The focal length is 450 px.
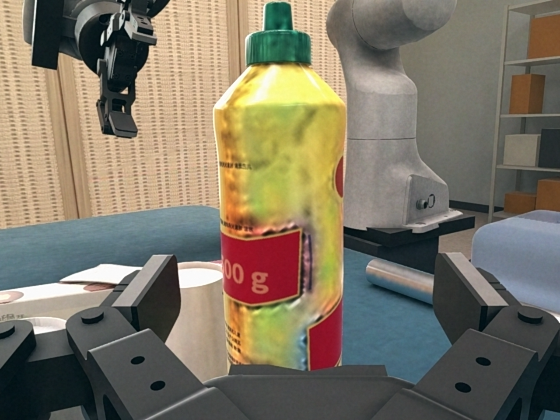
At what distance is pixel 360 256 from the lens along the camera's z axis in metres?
0.614

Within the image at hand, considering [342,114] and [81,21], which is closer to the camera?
[342,114]

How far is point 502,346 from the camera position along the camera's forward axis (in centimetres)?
8.2

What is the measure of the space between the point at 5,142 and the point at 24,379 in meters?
1.248

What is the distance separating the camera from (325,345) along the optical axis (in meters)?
0.206

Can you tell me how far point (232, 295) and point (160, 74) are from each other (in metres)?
1.224

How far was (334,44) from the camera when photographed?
0.762m

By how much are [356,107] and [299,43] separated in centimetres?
51.8

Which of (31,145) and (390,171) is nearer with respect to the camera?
(390,171)

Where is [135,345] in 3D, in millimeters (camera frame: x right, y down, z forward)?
(-28, 26, 86)

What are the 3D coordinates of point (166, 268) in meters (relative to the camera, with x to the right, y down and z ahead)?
(-0.035, 0.018, 0.138)

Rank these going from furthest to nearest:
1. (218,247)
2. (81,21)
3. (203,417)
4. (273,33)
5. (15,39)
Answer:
1. (15,39)
2. (218,247)
3. (81,21)
4. (273,33)
5. (203,417)

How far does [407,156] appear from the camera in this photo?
0.690 metres

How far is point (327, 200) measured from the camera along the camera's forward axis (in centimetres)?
19.3

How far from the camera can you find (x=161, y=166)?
134.2 centimetres

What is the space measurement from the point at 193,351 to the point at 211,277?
0.052 metres

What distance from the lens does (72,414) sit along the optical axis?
0.214 metres

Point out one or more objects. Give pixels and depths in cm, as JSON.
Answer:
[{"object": "yellow bottle", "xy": [272, 155], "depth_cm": 18.2}, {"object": "white card", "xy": [106, 272], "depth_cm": 42.3}]
